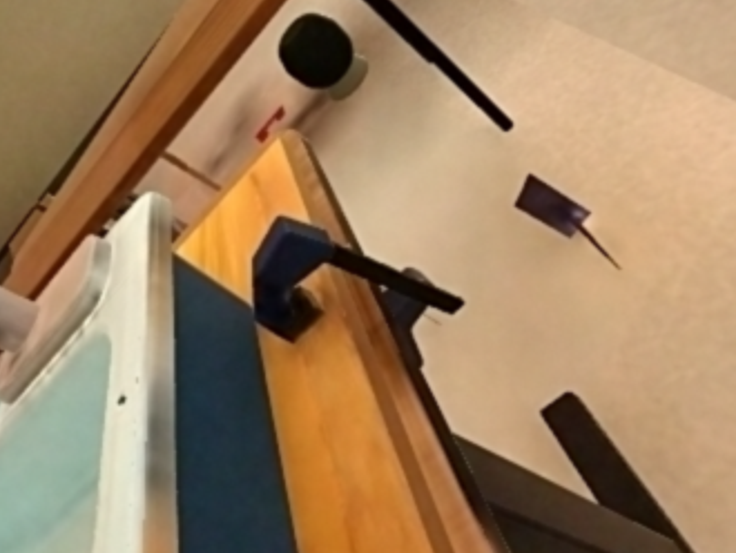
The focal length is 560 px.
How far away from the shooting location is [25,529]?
292mm

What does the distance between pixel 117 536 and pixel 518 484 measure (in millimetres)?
407

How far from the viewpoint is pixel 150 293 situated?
0.207m

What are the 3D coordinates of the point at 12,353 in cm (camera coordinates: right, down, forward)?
(-17.9, 4.0, 26.3)

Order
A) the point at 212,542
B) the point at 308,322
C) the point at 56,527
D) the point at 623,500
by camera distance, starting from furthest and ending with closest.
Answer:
1. the point at 623,500
2. the point at 56,527
3. the point at 308,322
4. the point at 212,542

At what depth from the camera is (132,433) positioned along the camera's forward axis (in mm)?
166

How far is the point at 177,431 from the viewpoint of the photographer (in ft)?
0.643

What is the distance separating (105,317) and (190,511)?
0.287 ft

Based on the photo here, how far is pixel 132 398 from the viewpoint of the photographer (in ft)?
0.579

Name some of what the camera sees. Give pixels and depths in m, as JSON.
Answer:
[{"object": "blue clamp", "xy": [304, 246], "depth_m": 0.236}]

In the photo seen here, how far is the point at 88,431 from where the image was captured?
10.30 inches

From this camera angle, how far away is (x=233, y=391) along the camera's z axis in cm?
24.0

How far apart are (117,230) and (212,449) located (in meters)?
0.125

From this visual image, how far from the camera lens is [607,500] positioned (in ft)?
2.603

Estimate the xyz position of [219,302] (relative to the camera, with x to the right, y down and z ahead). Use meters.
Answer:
(-0.075, 0.013, 0.276)

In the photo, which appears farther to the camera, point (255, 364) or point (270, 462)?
point (255, 364)

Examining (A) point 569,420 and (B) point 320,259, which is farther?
(A) point 569,420
